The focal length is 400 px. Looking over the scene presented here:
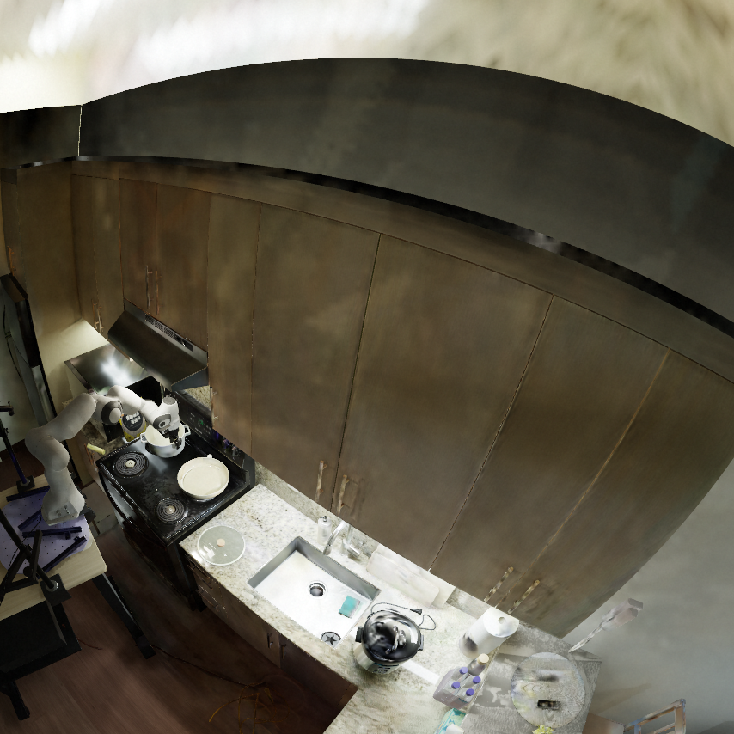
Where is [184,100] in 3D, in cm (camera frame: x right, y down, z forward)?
(-89.7, -130.7, 152.9)

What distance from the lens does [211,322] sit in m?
1.392

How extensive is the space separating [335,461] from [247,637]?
4.956 ft

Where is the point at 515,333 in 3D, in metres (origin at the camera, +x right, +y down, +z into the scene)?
(0.314, -0.073, 0.810)

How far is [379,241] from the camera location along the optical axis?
91.3 cm

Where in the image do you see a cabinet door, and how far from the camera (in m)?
(485, 321), 0.840 m

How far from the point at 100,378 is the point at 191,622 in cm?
166.4

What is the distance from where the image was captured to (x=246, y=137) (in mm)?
1411

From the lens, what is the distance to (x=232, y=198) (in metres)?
1.125

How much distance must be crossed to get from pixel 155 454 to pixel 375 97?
209.3cm

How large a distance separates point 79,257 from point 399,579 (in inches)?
103.28

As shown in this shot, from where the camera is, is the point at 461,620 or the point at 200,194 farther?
the point at 461,620

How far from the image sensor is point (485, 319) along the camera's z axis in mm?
838

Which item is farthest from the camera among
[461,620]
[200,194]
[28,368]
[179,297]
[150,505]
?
[28,368]

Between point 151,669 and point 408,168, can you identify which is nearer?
point 408,168

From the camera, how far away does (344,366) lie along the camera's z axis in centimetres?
110.7

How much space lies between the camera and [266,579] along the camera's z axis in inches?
70.54

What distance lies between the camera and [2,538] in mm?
1114
